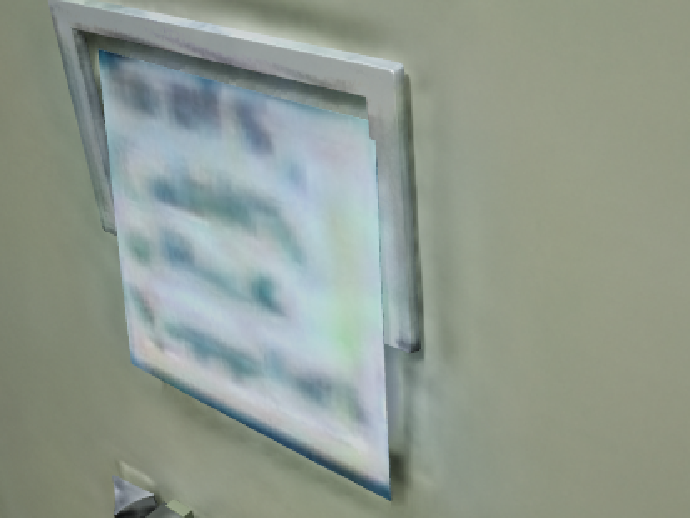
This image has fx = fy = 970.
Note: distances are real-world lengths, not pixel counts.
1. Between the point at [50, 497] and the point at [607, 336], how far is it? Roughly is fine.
~10 in
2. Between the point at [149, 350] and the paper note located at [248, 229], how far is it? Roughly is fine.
~2 in
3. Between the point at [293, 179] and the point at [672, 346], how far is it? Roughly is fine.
~3 in
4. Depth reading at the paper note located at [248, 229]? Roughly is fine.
The paper note located at [248, 229] sits about 7 in away.
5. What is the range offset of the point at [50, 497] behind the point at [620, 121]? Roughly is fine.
The gap is 8 in.
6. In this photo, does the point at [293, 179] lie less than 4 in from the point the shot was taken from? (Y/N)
N
